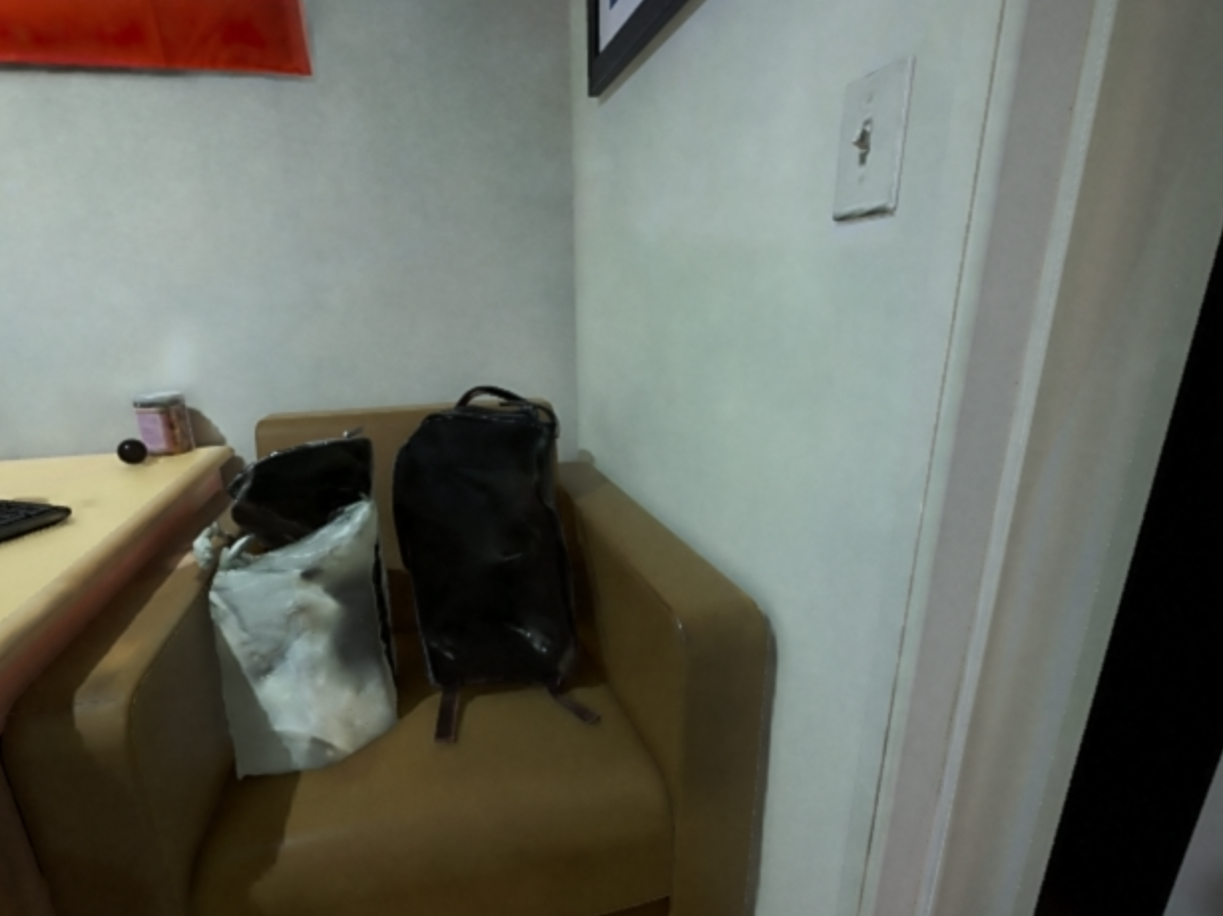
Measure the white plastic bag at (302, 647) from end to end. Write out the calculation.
True span: about 29.2 cm
Endpoints: (291, 543), (315, 768)
Span in the image = sqrt((315 - 291)^2 + (768 - 543)^2) = 226 px
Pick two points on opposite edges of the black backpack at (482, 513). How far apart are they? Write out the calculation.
True span: about 51.6 cm
Endpoints: (465, 392), (506, 682)
Span in the image = sqrt((506 - 465)^2 + (682 - 392)^2) = 293 px
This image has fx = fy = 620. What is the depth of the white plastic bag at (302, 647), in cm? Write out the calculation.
Distance = focal length * true span / span in the image = 620 * 29.2 / 226 = 80.1 cm
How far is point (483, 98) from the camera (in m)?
1.240
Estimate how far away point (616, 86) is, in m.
1.032
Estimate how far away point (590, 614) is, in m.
1.089
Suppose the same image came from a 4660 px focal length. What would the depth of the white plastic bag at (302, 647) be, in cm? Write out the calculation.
Distance = focal length * true span / span in the image = 4660 * 29.2 / 226 = 602.1 cm
